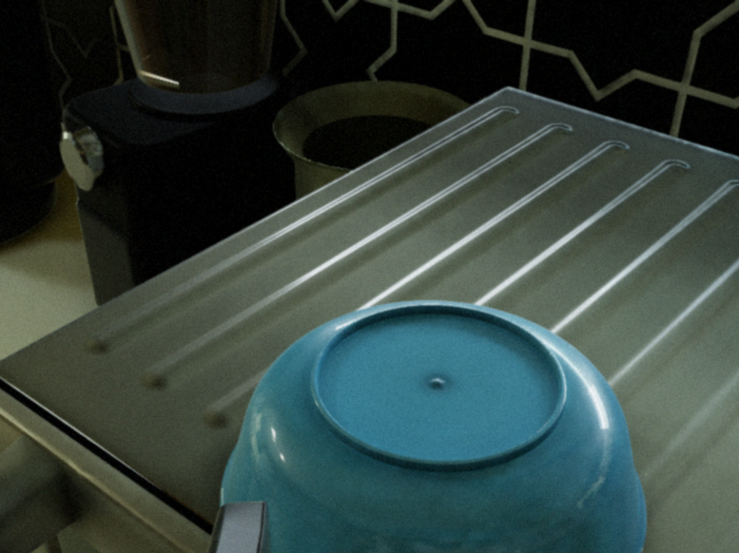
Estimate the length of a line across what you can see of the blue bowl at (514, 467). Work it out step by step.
Real size ≈ 10.8 cm
Edges: (221, 482), (640, 482)
Size in the image = 640 - 221 = 419 px
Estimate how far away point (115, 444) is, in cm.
30.6
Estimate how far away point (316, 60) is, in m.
0.782
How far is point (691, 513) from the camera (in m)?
0.282
